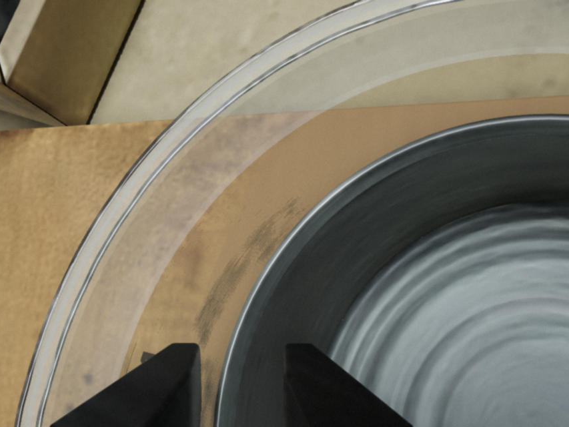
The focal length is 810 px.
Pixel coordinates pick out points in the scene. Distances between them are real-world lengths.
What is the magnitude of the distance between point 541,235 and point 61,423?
0.293ft

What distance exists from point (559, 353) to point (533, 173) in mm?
30

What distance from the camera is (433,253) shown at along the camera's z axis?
0.147 m

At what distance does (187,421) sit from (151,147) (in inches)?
1.39

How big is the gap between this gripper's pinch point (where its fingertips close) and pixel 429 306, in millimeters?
41

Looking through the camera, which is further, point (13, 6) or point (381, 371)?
point (13, 6)

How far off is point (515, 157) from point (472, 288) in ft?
0.092

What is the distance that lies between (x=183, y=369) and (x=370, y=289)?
55mm

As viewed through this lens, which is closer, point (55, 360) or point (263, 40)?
point (55, 360)

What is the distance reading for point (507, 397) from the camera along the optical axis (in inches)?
5.34

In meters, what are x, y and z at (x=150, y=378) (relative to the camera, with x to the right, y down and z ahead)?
(-0.017, 0.020, 0.101)

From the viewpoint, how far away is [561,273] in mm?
138

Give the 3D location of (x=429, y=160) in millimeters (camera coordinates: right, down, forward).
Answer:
(22, -8, 124)

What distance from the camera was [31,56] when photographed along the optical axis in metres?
0.195

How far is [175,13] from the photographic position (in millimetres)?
224

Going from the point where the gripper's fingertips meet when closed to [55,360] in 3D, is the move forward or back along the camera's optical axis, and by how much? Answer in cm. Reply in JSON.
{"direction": "back", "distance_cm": 1.9}

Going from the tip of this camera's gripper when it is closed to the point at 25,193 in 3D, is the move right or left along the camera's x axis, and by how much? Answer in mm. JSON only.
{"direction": "left", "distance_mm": 56}

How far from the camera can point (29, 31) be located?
19.2 cm

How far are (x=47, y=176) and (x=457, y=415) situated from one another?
112 mm

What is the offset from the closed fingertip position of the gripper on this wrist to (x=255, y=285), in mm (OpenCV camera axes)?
(2, -14, 3)

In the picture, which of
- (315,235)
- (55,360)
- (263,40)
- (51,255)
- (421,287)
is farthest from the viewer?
(263,40)

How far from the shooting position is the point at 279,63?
0.335 ft

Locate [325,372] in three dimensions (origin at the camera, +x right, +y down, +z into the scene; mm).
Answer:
(5, 20, 104)

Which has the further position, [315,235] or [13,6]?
[13,6]

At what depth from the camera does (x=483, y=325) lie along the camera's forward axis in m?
0.140

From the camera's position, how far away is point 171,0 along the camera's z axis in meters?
0.226

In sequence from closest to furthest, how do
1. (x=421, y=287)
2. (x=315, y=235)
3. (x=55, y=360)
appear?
1. (x=55, y=360)
2. (x=315, y=235)
3. (x=421, y=287)
